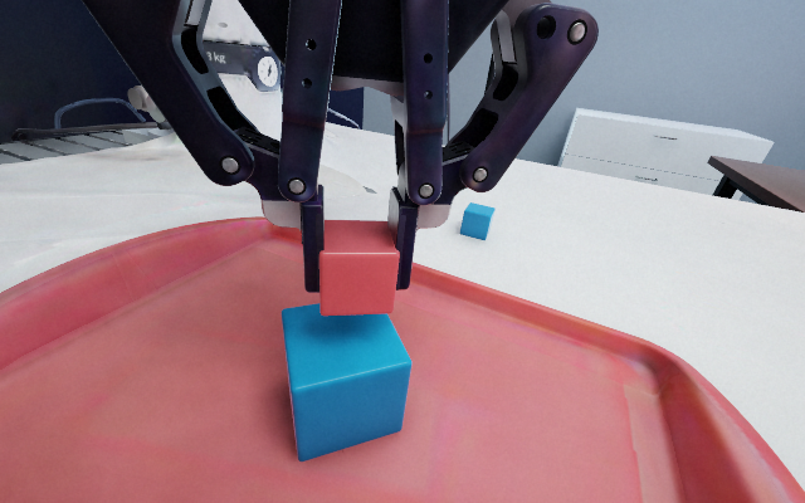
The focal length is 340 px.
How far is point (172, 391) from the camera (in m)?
0.177
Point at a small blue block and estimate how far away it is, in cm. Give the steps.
Position in the image: (483, 219)
Edges: (472, 237), (481, 205)
Size in pixels = sqrt((481 - 472)**2 + (237 - 205)**2) = 33 px
Physical size ~ 3.6 cm
Depth = focal length * physical size / size in pixels = 340 * 3.6 / 33 = 37.1 cm
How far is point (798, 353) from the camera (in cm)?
25.7
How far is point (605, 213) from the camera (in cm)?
48.3
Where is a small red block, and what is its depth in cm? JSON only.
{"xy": [344, 284], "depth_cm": 12.8}
